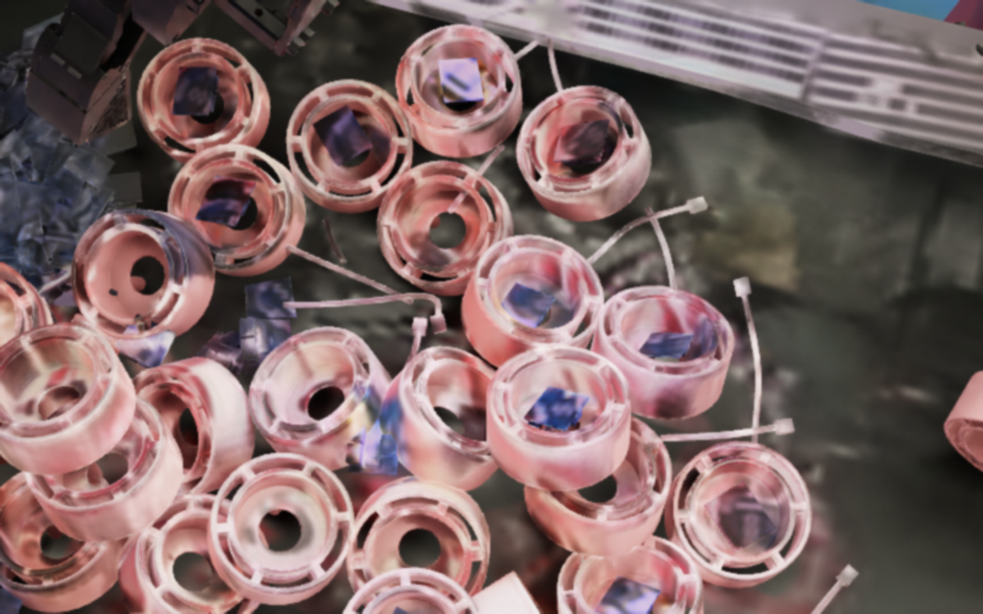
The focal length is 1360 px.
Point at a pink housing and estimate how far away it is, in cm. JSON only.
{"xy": [597, 385], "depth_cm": 53.3}
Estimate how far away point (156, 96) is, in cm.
61.4
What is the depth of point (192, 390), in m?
0.55
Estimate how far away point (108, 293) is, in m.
0.59
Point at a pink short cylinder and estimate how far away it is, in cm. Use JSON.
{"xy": [173, 106], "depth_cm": 61.5}
